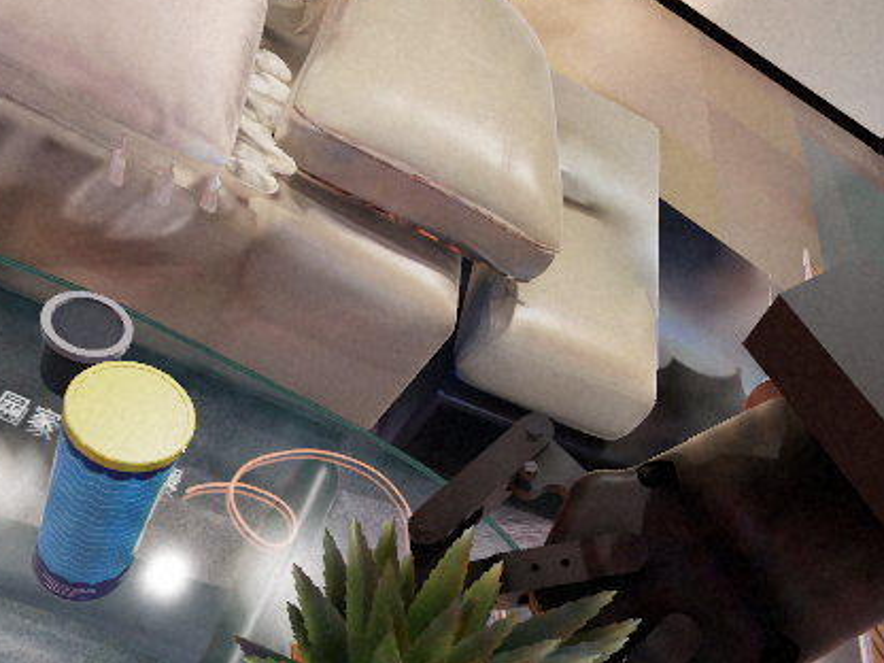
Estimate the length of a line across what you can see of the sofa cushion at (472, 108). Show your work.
Physical span ≈ 36.9 cm
Endpoints: (318, 29), (558, 153)
Span in the image = √((558 − 318)² + (153 − 29)²) = 270 px
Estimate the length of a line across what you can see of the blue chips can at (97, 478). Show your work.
Physical span ≈ 6.5 cm
Endpoints: (55, 459), (156, 506)
Span in the image = √((156 − 55)² + (506 − 459)²) = 111 px
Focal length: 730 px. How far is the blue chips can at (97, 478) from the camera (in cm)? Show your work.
Depth = focal length × physical span / span in the image = 730 × 6.5 / 111 = 42.7 cm
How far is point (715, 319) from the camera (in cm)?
151.4
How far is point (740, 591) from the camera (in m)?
0.213
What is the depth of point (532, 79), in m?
1.100
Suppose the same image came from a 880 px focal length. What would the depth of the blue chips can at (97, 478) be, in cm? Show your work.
Depth = focal length × physical span / span in the image = 880 × 6.5 / 111 = 51.5 cm
